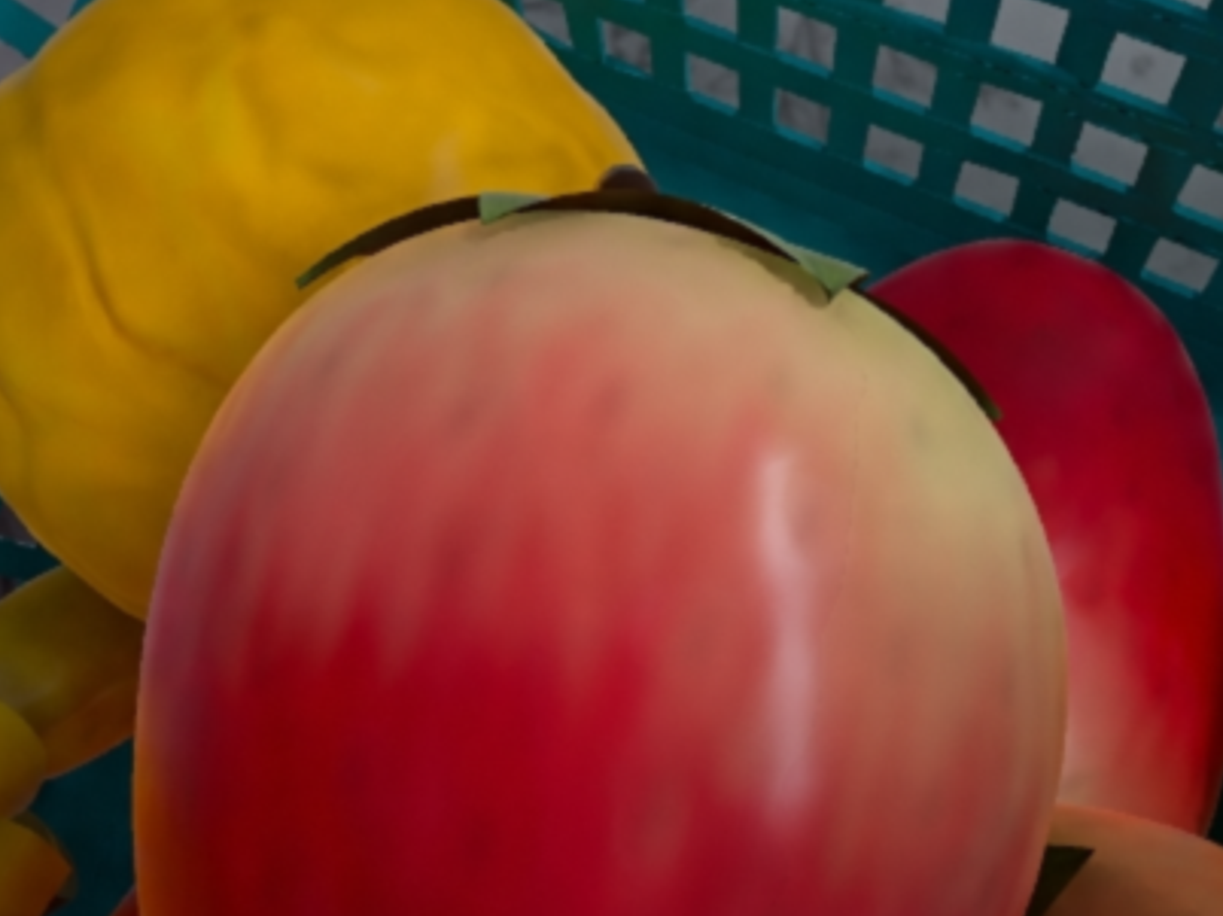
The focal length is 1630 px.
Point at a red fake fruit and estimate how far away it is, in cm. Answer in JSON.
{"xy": [731, 771], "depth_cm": 7.7}
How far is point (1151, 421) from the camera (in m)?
0.148
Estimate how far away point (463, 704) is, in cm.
7.9
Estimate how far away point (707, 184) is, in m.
0.194
